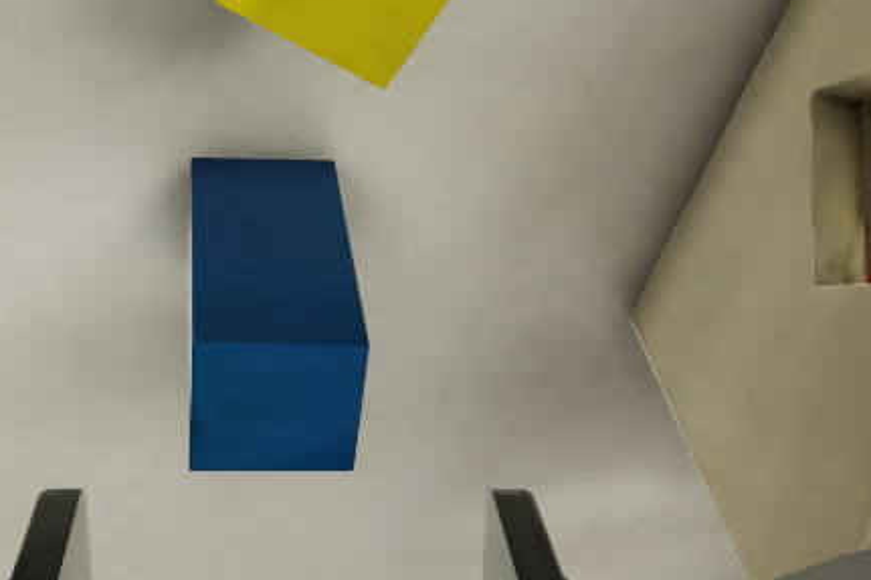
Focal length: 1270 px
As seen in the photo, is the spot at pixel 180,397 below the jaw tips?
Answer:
nope
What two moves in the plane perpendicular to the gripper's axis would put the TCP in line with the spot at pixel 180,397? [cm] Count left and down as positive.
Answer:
[2.3, 2.3]
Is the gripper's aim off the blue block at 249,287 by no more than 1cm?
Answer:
nope
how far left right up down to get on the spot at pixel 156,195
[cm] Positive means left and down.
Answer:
[2.6, -3.0]
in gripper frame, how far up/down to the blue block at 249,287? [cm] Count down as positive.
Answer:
-2.6
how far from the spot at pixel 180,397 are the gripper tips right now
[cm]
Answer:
10.0
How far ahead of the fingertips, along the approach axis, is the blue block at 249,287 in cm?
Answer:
3.5
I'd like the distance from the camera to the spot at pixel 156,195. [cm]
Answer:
26.1
